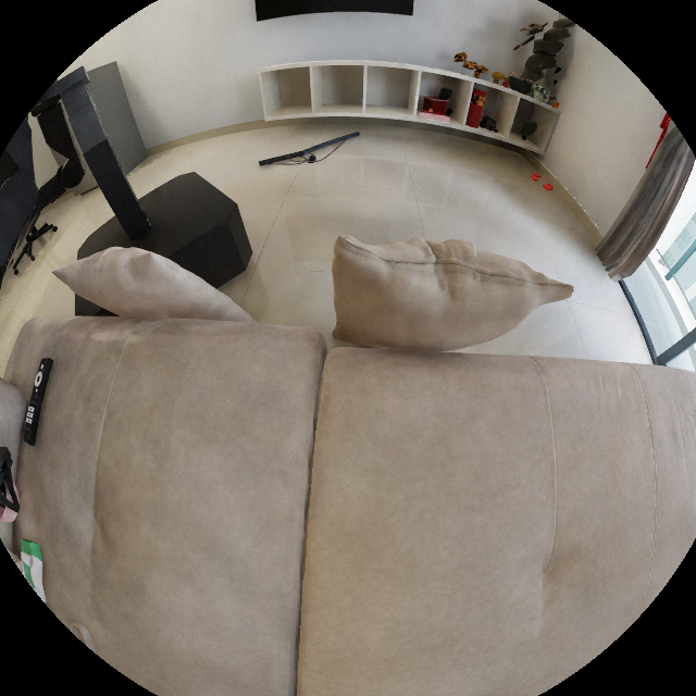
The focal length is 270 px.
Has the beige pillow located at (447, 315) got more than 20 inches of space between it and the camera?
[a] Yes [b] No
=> b
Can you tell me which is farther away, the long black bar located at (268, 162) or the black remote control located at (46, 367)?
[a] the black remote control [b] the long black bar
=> b
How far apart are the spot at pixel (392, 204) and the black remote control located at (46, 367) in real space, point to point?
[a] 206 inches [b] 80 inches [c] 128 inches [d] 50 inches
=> d
